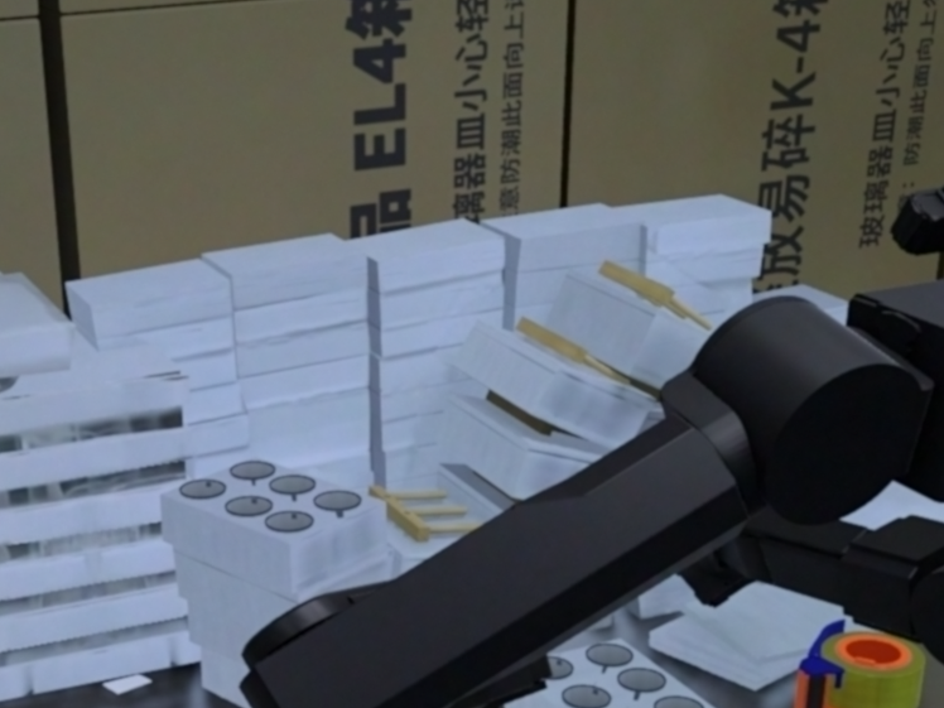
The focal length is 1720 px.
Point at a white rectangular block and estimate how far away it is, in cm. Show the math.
Location: (601, 409)
Edges: (469, 334), (642, 426)
Apparent size = √((642 - 469)² + (426 - 334)²) = 196 px
Actual size ≈ 24.2 cm
Distance from the camera = focal length · actual size / apparent size = 1720 · 24.2 / 196 = 212.4 cm
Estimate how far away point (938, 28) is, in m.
2.432
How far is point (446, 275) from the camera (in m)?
2.119
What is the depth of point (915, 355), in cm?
112.9
